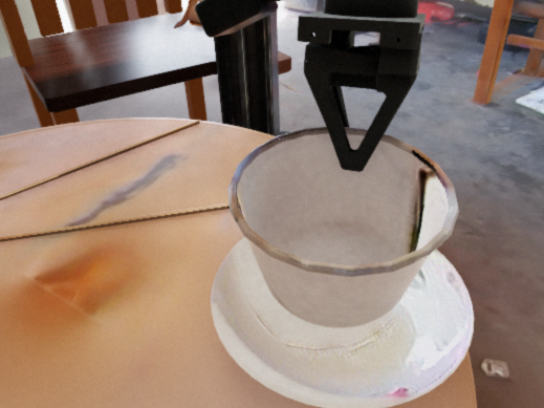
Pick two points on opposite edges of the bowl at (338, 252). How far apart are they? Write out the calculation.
True size ~ 12.5 cm
Opposite edges: (252, 151), (414, 277)
Apparent size = sqrt((414 - 252)**2 + (277 - 151)**2) = 205 px
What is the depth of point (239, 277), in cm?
34.1
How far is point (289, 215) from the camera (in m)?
0.334
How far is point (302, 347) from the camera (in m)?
0.313
